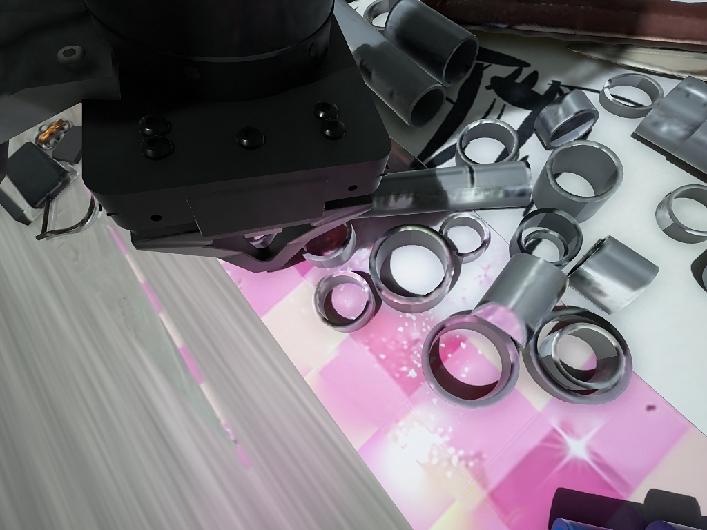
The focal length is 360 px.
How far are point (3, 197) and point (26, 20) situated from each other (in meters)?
0.77

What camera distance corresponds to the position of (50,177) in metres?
0.62

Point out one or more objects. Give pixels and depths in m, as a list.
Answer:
- black rectangular box (34, 181): 0.619 m
- gray pipe ring (612, 364): 0.128 m
- gray pipe offcut (525, 306): 0.129 m

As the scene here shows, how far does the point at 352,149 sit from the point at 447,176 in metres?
0.09

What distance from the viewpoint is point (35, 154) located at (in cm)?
64.2

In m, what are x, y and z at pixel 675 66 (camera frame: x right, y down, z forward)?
(0.155, -0.096, 0.172)

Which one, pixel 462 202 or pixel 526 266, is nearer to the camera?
pixel 526 266

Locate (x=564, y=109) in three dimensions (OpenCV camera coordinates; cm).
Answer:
(9.2, -6.8, 15.5)

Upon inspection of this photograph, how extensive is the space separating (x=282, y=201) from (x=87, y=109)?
0.146ft

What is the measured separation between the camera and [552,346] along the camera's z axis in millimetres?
130

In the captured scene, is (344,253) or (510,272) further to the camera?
(344,253)

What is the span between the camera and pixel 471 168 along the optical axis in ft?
0.52

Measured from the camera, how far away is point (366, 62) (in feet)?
0.61

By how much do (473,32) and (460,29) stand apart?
0.129 feet

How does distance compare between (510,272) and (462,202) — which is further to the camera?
(462,202)

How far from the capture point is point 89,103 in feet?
0.25

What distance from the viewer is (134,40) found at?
0.235 feet

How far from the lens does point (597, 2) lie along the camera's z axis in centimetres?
18.1
